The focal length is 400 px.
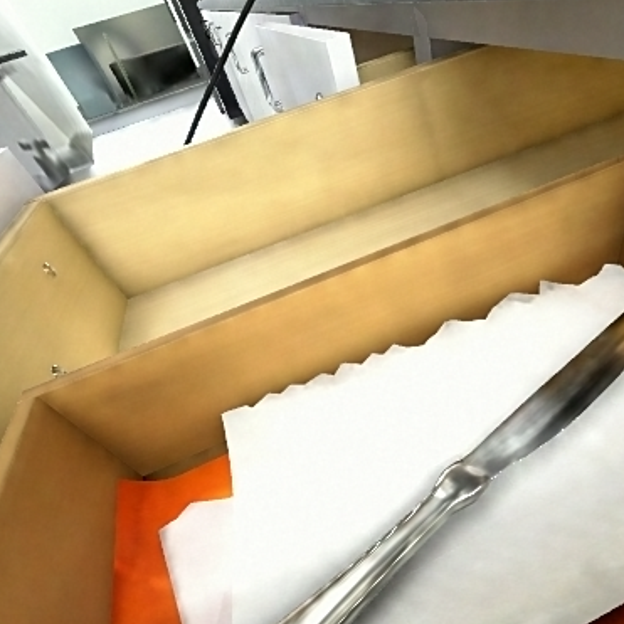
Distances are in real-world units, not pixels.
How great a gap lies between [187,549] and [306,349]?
0.087 meters

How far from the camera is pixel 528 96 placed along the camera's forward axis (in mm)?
343

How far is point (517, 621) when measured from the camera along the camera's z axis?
0.243 feet

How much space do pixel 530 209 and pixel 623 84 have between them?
0.298m

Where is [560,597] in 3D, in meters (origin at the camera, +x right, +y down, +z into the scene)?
(0.064, 0.074, 0.074)

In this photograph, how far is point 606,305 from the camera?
158 mm

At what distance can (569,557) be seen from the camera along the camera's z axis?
0.274ft

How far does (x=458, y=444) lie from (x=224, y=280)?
0.798 ft

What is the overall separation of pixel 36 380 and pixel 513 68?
0.371 m

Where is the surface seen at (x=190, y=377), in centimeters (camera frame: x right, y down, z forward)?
(-4.2, 3.1, 16.6)

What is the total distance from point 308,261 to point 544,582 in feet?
0.869

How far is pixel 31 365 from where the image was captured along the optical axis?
0.713 feet

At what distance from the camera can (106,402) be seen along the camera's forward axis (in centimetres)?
16.4

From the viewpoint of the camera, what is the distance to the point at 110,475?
0.165m

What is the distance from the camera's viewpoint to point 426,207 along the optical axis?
0.330 m

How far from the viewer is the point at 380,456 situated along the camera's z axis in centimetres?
14.0

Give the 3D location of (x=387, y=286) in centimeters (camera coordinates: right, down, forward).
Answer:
(3.4, -0.6, 16.3)
